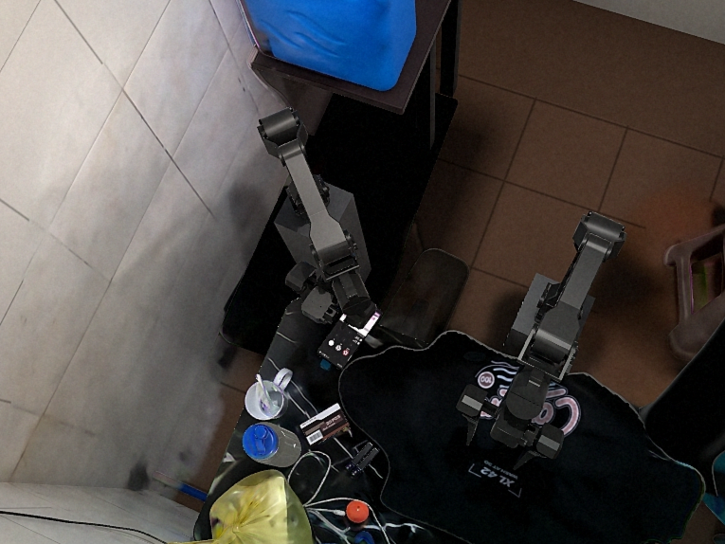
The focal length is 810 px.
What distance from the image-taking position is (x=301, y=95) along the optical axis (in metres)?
2.390

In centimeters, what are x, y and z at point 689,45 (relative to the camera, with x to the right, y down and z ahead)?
(106.9, -74.2, 264.4)

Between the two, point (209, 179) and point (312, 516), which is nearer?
point (312, 516)

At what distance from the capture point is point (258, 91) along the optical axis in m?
2.123

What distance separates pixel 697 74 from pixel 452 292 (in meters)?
1.104

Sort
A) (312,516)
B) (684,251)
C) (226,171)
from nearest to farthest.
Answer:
1. (312,516)
2. (226,171)
3. (684,251)

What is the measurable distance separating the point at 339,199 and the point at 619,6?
53.90 inches

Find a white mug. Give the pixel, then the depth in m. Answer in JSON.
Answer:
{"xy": [259, 401], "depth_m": 1.764}

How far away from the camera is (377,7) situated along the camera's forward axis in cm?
160.2

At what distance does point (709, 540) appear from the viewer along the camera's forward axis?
7.307 feet

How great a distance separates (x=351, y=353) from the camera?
178.4cm

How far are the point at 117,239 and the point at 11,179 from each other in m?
0.409

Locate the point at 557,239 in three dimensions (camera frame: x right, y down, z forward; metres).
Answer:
(0.603, -0.101, 2.498)

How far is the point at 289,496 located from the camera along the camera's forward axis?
5.428 feet

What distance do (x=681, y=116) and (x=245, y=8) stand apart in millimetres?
1498

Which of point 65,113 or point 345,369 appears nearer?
point 65,113

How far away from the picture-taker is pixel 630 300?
2.427 meters

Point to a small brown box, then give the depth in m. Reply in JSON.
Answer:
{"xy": [316, 431], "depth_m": 1.738}

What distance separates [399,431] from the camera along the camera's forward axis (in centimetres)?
171.7
